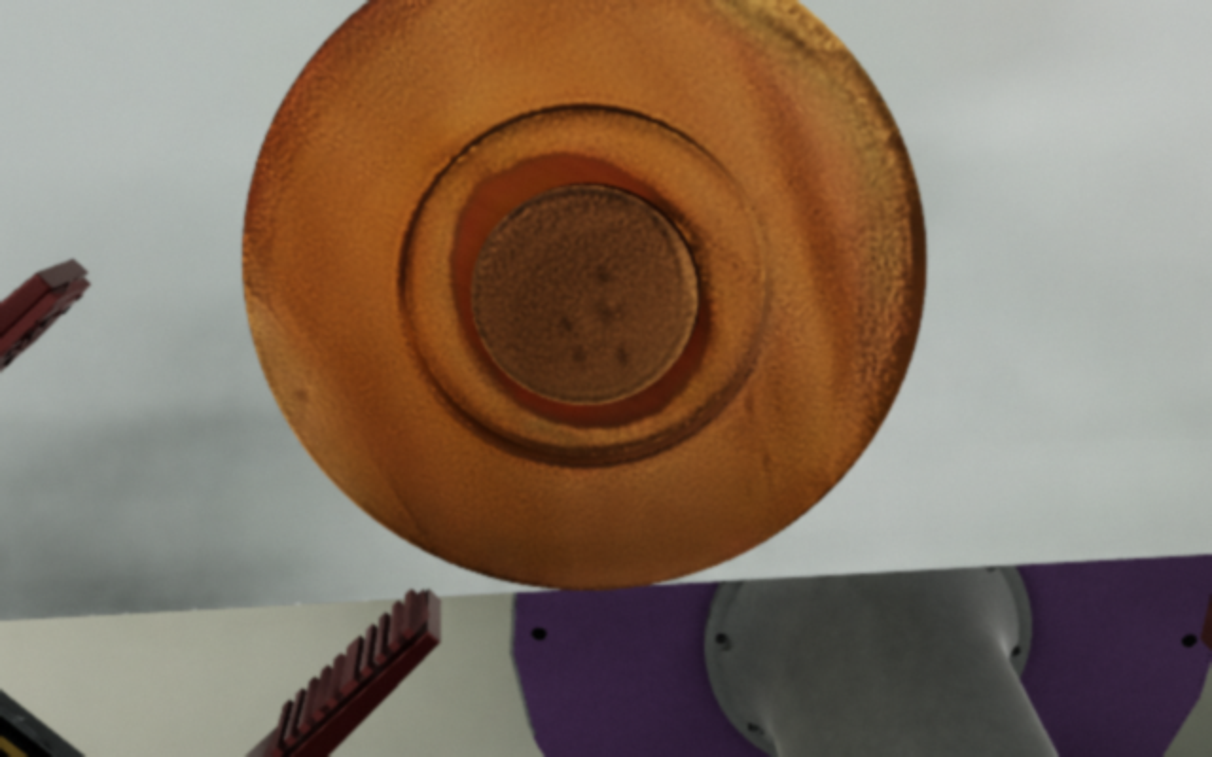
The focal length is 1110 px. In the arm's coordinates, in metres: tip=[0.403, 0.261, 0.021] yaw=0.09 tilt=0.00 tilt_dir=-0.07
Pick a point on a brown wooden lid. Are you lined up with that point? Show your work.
Brown wooden lid: pixel (516, 362)
Where the gripper would land: (579, 287)
Offset right in the picture ≈ -0.008 m
Offset up in the picture ≈ -0.009 m
Picture right, in the arm's axes = (cos(yaw), sin(yaw)) = (cos(0.09), sin(0.09)) = (0.996, 0.090)
Picture up, in the arm's axes = (-sin(yaw), cos(yaw)) = (-0.090, 0.996)
Move = offset right × picture right + offset up × picture up = -0.008 × (0.996, 0.090) + (-0.009) × (-0.090, 0.996) = (-0.007, -0.010) m
New position = tip + move = (0.403, 0.261) + (-0.007, -0.010) = (0.396, 0.251) m
Length of the move = √((-0.007)² + (-0.010)²) = 0.012 m
Lined up (within 0.02 m)? 0.012 < 0.02, so yes
